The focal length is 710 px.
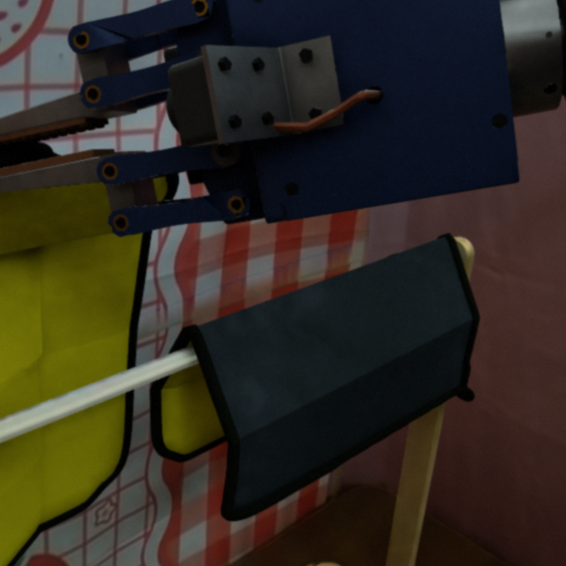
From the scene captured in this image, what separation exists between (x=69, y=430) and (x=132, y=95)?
265 mm

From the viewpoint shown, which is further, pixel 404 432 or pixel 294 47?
pixel 404 432

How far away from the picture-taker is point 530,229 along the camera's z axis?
0.786 m

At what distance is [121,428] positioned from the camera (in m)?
0.475

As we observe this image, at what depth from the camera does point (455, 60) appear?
0.714 feet

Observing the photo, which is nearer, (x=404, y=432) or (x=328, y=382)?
(x=328, y=382)

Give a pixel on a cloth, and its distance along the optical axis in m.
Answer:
(403, 326), 0.555 m

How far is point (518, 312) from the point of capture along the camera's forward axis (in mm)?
819

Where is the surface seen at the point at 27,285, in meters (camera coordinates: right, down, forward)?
(-0.135, 0.002, 0.369)

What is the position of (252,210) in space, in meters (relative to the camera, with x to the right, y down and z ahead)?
(-0.011, -0.025, 0.247)

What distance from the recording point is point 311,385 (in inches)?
19.00

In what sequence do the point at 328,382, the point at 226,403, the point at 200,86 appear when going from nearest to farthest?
the point at 200,86, the point at 226,403, the point at 328,382

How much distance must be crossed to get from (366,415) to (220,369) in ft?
0.494

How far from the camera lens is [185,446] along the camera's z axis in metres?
0.514

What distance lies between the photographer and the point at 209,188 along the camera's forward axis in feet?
0.816

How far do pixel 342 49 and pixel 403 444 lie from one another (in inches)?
32.49

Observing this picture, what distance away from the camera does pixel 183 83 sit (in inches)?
8.15

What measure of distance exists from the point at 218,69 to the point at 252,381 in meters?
0.279
